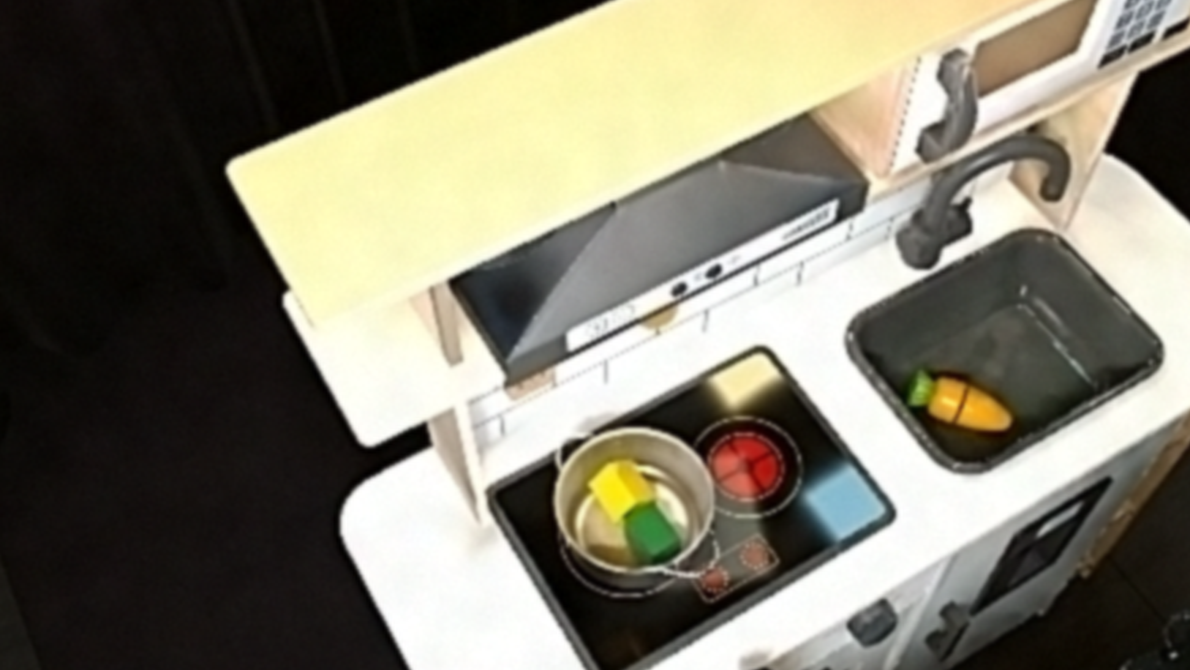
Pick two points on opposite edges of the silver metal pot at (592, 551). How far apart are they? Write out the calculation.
Real span ≈ 12.5 cm
Edges: (631, 427), (640, 588)
Span in the image = √((640 - 631)² + (588 - 427)²) = 161 px
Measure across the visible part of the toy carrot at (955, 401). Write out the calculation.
Real span ≈ 9.3 cm
Edges: (909, 386), (1012, 421)
Span in the image = √((1012 - 909)² + (421 - 386)²) = 109 px
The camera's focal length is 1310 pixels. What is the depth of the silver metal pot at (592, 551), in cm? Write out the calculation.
Depth = focal length · real span / span in the image = 1310 · 12.5 / 161 = 101.7 cm
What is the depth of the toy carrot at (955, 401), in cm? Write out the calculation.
Depth = focal length · real span / span in the image = 1310 · 9.3 / 109 = 111.8 cm
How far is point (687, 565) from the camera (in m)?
1.008
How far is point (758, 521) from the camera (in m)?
1.043
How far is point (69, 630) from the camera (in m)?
1.570
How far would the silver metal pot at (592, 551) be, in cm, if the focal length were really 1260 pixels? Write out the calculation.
Depth = focal length · real span / span in the image = 1260 · 12.5 / 161 = 97.8 cm
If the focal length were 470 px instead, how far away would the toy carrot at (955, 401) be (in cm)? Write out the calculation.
Depth = focal length · real span / span in the image = 470 · 9.3 / 109 = 40.1 cm
